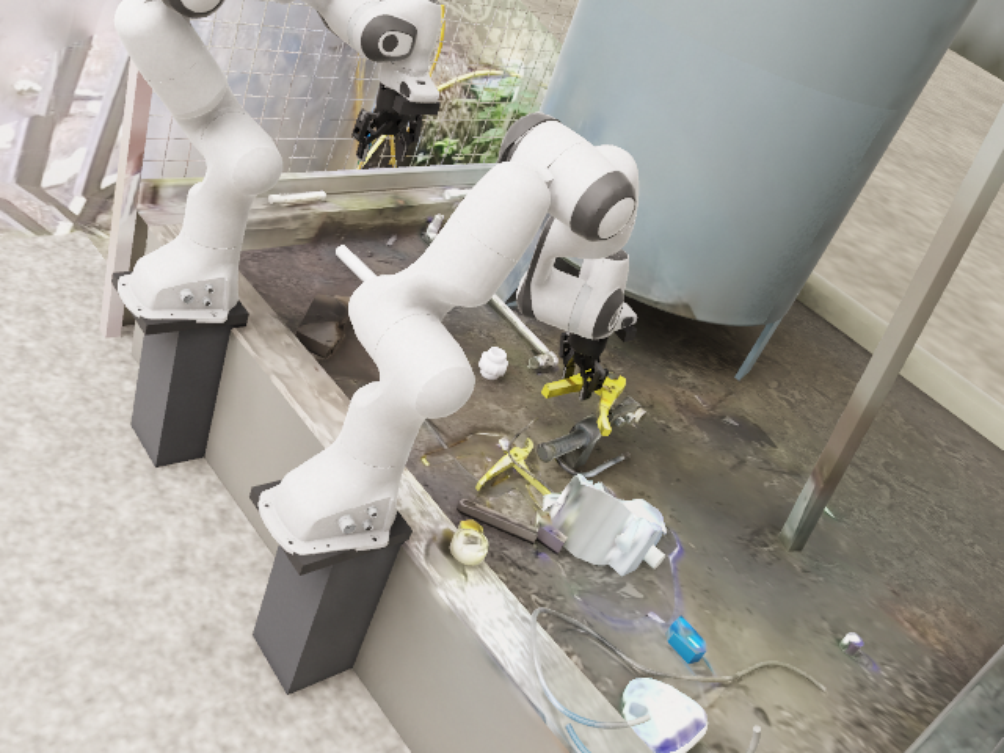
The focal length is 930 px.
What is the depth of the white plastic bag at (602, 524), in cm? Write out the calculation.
Physical size ≈ 21.6 cm
Opposite edges: (543, 500), (650, 545)
Size in the image = √((650 - 543)² + (545 - 500)²) = 116 px
Distance from the camera = focal length · physical size / size in the image = 930 · 21.6 / 116 = 173.2 cm
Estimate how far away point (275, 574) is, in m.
1.607
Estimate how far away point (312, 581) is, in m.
1.507
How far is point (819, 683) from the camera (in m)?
1.685
